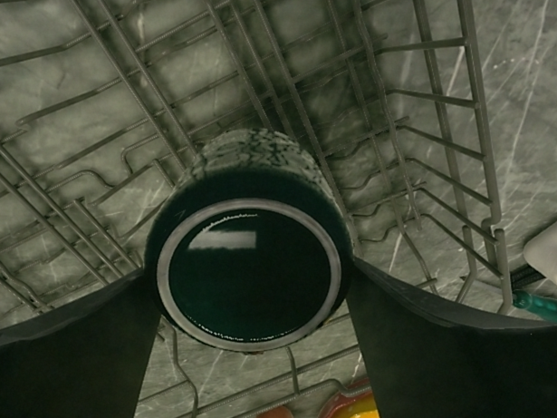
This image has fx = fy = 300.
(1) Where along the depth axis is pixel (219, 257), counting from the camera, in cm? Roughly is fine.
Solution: 11 cm
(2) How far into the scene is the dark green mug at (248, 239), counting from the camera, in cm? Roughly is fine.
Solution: 11 cm
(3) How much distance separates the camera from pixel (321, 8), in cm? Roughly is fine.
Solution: 20 cm
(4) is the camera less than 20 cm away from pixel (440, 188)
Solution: No
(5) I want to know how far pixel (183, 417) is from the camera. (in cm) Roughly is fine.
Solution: 28 cm
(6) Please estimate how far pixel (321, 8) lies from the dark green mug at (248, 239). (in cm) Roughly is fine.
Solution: 18 cm
